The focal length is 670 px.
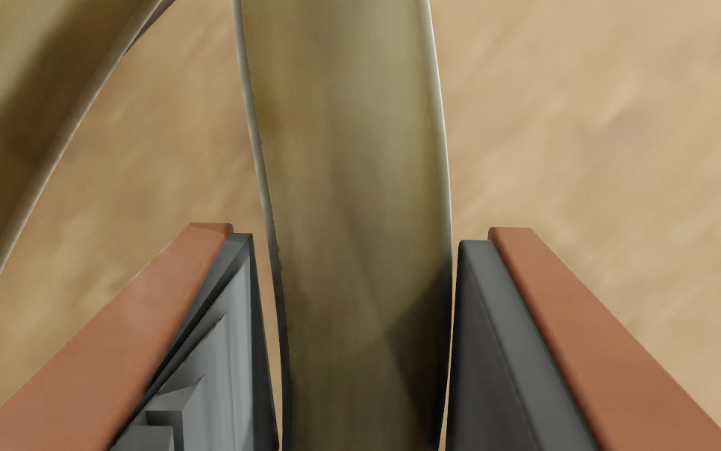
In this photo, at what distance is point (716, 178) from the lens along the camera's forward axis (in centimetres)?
14.2

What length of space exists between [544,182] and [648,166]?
0.022 metres

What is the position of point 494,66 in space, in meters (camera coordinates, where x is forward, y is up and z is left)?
(0.138, 0.033, -0.028)

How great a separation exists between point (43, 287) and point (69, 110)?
105mm

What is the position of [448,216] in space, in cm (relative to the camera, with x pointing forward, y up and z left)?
(6.2, 0.1, -0.8)

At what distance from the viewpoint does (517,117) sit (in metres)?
0.140

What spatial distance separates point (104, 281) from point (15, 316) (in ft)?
0.079

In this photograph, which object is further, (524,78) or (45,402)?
(524,78)

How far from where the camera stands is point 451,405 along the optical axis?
2.63 inches

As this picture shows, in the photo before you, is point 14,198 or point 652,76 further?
point 652,76

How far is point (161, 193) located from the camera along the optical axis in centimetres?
14.8

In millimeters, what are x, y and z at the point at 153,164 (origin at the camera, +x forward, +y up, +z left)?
(146, 13, 45)

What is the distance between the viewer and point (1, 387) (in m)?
0.162

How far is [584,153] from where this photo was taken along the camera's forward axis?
0.142m

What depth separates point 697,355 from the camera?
0.152m

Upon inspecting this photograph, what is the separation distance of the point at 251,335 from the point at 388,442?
0.016 m

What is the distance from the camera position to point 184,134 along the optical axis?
0.144 metres

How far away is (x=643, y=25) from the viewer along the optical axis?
0.135 m

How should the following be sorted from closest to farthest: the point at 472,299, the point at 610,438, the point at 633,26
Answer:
1. the point at 610,438
2. the point at 472,299
3. the point at 633,26

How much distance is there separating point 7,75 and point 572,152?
0.112m

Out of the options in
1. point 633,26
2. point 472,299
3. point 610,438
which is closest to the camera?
point 610,438

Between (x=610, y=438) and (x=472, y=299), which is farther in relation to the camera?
(x=472, y=299)
